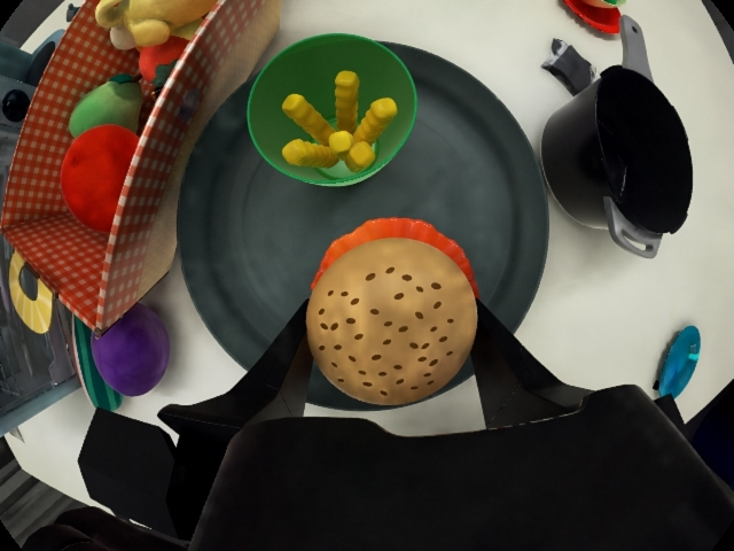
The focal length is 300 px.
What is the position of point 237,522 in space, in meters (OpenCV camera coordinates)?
(-0.008, 0.015, 0.013)

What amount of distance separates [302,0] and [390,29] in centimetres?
8.7

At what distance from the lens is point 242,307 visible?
213 millimetres

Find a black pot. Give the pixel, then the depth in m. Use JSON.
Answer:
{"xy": [627, 121], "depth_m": 0.166}

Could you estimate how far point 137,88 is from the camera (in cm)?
16.1

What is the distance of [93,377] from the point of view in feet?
0.631

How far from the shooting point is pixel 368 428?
0.78 inches

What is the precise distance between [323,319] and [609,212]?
173mm

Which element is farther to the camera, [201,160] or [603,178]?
[201,160]

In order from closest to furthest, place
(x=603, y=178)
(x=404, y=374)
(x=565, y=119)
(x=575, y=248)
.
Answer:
(x=404, y=374), (x=603, y=178), (x=565, y=119), (x=575, y=248)

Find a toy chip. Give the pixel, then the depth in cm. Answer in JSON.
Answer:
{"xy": [351, 79], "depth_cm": 13.9}

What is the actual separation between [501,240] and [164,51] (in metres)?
0.298

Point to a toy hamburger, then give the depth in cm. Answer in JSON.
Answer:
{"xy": [389, 308], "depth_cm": 9.7}

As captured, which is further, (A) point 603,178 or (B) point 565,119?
(B) point 565,119

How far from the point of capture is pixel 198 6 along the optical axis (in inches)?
4.75

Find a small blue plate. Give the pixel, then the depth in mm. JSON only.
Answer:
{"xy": [687, 340], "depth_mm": 217}

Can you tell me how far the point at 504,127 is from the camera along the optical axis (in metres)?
0.174

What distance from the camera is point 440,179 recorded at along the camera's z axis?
7.91 inches

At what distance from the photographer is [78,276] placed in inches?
5.68

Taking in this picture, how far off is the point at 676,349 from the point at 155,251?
1.726 feet

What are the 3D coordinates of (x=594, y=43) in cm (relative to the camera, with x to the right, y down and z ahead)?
(23.3, -23.8, 18.2)
